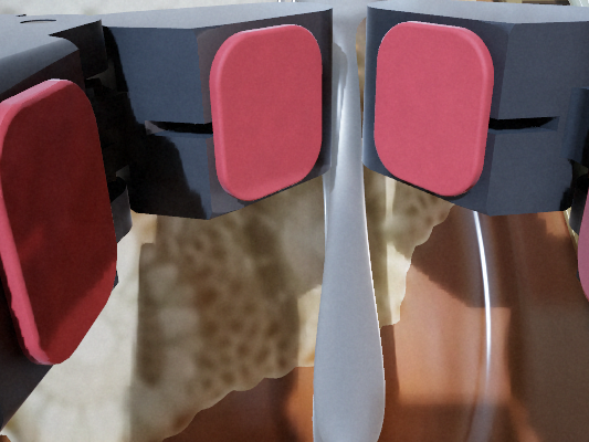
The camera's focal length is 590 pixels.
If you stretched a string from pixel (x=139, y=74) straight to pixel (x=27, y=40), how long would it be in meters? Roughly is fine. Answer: 0.03
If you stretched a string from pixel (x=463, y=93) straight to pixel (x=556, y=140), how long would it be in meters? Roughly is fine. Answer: 0.02
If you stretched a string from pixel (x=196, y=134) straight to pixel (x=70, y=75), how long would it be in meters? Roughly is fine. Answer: 0.04
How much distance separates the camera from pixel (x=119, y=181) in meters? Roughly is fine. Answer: 0.12
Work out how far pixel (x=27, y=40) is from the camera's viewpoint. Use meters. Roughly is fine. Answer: 0.08
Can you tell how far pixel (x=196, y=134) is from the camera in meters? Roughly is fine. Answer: 0.12
